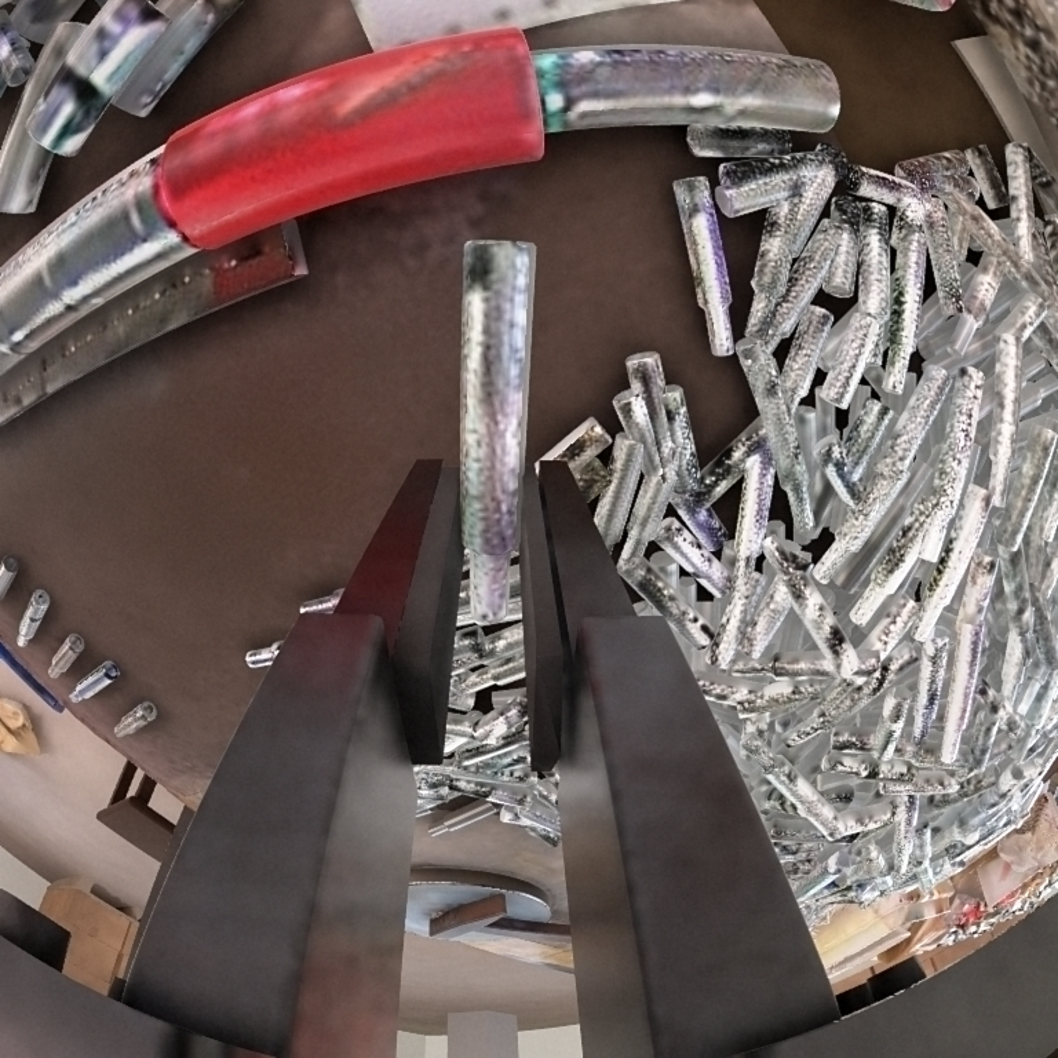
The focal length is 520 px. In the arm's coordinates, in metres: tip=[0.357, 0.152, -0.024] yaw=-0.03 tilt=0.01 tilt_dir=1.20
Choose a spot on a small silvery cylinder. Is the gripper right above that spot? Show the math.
Small silvery cylinder: pixel (1013, 437)
Where the gripper would land: (495, 404)
Offset right in the picture ≈ 0.143 m
Offset up in the picture ≈ 0.013 m, after correcting for the viewing angle (in raw pixels, the point is below the landing spot)
Picture right, in the arm's axes = (cos(yaw), sin(yaw)) = (cos(-0.03), sin(-0.03)) = (1.000, -0.030)
Picture up, in the arm's axes = (-sin(yaw), cos(yaw)) = (0.030, 1.000)
Move = offset right × picture right + offset up × picture up = 0.143 × (1.000, -0.030) + 0.013 × (0.030, 1.000) = (0.143, 0.009) m
New position = tip + move = (0.357, 0.152) + (0.143, 0.009) = (0.500, 0.161) m
Length of the move = √(0.143² + 0.009²) = 0.143 m
Lined up (within 0.02 m)? 0.143 ≥ 0.02, so no
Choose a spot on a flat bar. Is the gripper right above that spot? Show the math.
Flat bar: pixel (101, 342)
Where the gripper would land: (495, 404)
Offset right in the picture ≈ -0.114 m
Offset up in the picture ≈ 0.029 m
Picture right, in the arm's axes = (cos(yaw), sin(yaw)) = (cos(-0.03), sin(-0.03)) = (1.000, -0.030)
Picture up, in the arm's axes = (-sin(yaw), cos(yaw)) = (0.030, 1.000)
Move = offset right × picture right + offset up × picture up = -0.114 × (1.000, -0.030) + 0.029 × (0.030, 1.000) = (-0.113, 0.032) m
New position = tip + move = (0.357, 0.152) + (-0.113, 0.032) = (0.244, 0.184) m
Length of the move = √((-0.113)² + 0.032²) = 0.117 m
Lined up (within 0.02 m)? 0.117 ≥ 0.02, so no
